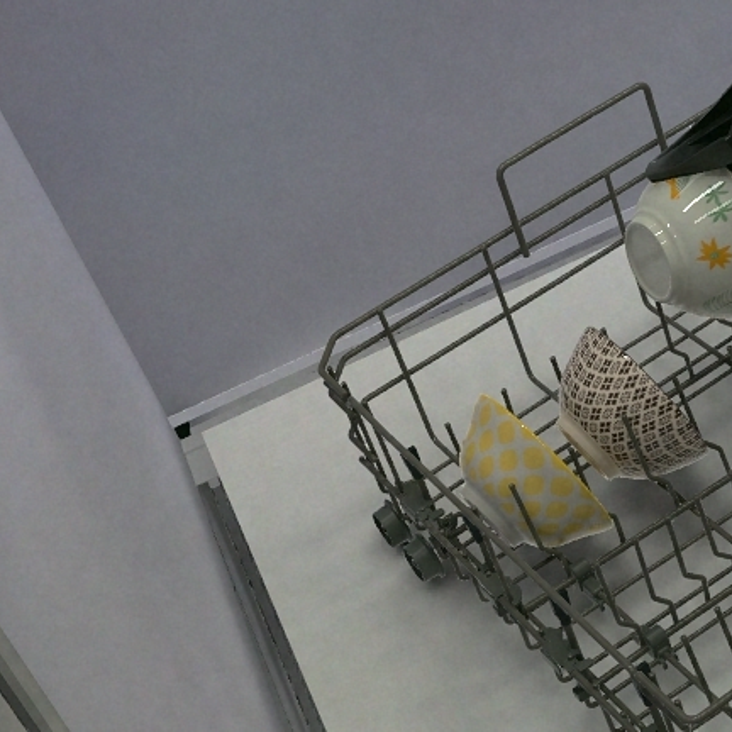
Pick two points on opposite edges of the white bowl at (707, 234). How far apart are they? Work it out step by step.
Actual size ≈ 9.6 cm
Edges: (682, 176), (710, 318)
Size in the image = √((710 - 682)² + (318 - 176)²) = 145 px
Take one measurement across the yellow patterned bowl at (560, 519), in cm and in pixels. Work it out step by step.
Actual size ≈ 9.8 cm
Edges: (466, 433), (572, 540)
Size in the image = √((572 - 466)² + (540 - 433)²) = 151 px
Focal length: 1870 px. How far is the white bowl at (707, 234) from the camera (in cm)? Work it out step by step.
Depth = focal length × actual size / size in the image = 1870 × 9.6 / 145 = 123.8 cm
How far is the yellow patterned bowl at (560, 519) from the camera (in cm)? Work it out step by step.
Depth = focal length × actual size / size in the image = 1870 × 9.8 / 151 = 121.4 cm
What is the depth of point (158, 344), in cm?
149.9
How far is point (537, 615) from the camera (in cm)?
125.8
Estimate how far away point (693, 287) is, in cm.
120.3
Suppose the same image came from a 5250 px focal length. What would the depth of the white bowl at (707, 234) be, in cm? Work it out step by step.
Depth = focal length × actual size / size in the image = 5250 × 9.6 / 145 = 347.6 cm
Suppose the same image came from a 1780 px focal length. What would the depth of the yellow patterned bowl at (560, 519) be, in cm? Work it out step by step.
Depth = focal length × actual size / size in the image = 1780 × 9.8 / 151 = 115.5 cm
